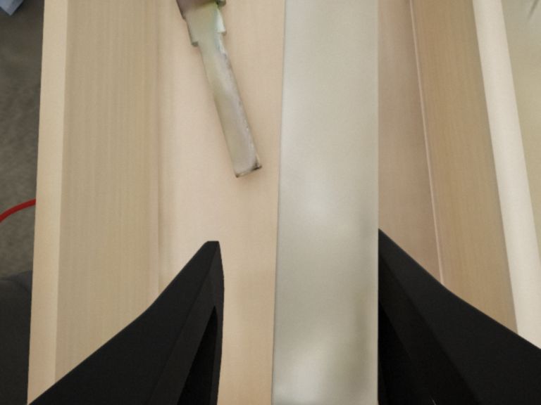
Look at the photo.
### Check whether the brush seen at (203, 17) sits less than 300 millimeters away from the jaw tips. Reply YES or NO.
YES

